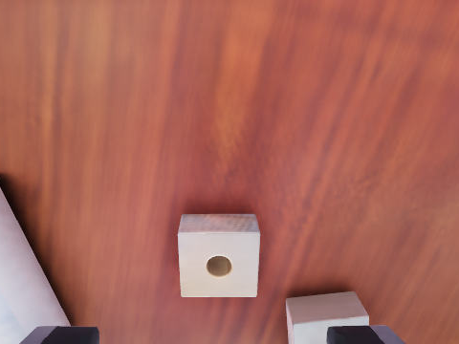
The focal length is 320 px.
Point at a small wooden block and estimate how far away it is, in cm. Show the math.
Position in the image: (205, 253)
Endpoints: (218, 214), (218, 297)
Size in pixels = 297 - 214 = 83 px
Real size ~ 3.2 cm
Distance = focal length * real size / size in pixels = 320 * 3.2 / 83 = 12.3 cm
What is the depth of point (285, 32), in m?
0.102
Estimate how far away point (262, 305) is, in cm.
14.2
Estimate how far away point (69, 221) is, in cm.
12.6
